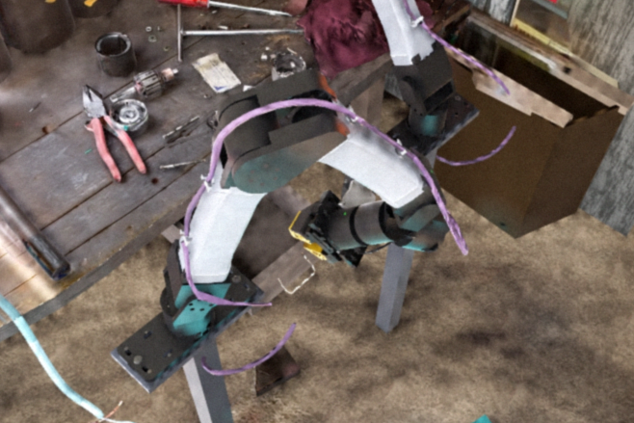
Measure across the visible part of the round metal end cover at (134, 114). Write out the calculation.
Actual size: about 6.0 cm
Edges: (109, 114), (148, 114)
Size in pixels = 148 - 109 = 39 px
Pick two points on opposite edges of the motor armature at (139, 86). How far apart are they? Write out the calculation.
Actual size: about 12.2 cm
Edges: (110, 100), (177, 70)
Size in pixels = sqrt((177 - 110)^2 + (100 - 70)^2) = 73 px
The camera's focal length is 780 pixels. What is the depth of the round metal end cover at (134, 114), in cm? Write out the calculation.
Distance from the camera = focal length * actual size / size in pixels = 780 * 6.0 / 39 = 120.0 cm
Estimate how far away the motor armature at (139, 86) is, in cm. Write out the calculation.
Distance from the camera = focal length * actual size / size in pixels = 780 * 12.2 / 73 = 130.4 cm
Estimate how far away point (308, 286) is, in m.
1.998
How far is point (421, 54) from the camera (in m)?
1.215
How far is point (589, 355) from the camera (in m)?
1.990
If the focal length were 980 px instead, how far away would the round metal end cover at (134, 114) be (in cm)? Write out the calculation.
Distance from the camera = focal length * actual size / size in pixels = 980 * 6.0 / 39 = 150.8 cm
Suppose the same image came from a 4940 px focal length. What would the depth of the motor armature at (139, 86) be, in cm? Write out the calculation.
Distance from the camera = focal length * actual size / size in pixels = 4940 * 12.2 / 73 = 825.6 cm
